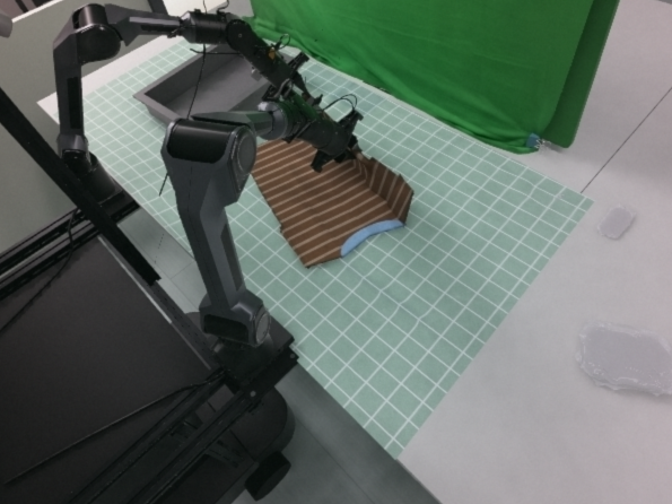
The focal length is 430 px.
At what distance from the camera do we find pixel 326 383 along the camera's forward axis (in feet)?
2.492

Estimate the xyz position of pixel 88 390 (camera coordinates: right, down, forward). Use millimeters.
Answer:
(-476, 266, 834)

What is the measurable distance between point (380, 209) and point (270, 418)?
0.728 metres

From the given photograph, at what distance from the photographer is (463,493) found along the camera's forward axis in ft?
2.131

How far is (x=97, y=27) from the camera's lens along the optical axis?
74.6 cm

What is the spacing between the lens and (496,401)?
71.7 cm

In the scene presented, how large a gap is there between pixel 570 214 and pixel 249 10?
4.163 feet

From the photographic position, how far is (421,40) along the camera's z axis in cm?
104.2

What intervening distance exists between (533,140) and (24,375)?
119.9 centimetres

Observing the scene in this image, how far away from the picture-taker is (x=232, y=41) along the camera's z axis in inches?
34.13

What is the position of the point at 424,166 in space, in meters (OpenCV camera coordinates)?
(0.210, -0.204, 1.025)

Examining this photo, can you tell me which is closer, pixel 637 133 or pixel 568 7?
pixel 568 7

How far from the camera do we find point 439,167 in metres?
1.018

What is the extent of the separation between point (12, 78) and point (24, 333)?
97.1cm

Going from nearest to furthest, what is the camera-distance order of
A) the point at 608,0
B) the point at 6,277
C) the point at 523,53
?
the point at 608,0, the point at 523,53, the point at 6,277

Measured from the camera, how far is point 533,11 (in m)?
0.818

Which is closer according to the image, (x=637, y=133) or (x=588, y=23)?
(x=588, y=23)
